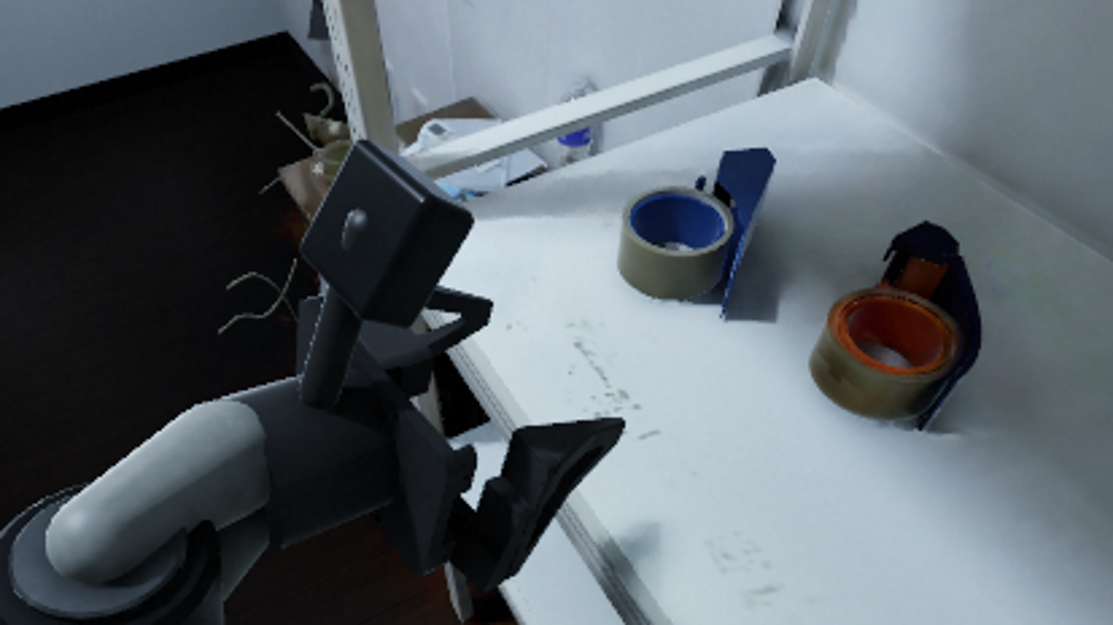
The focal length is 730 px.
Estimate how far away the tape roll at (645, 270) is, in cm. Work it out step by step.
True span ≈ 8.5 cm
Opposite edges: (620, 229), (727, 256)
Apparent span = sqrt((727 - 620)^2 + (256 - 229)^2) = 110 px
Depth = focal length * true span / apparent span = 730 * 8.5 / 110 = 56.4 cm
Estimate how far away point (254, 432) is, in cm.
23.1
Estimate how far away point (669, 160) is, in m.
0.71
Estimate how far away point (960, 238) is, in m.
0.62
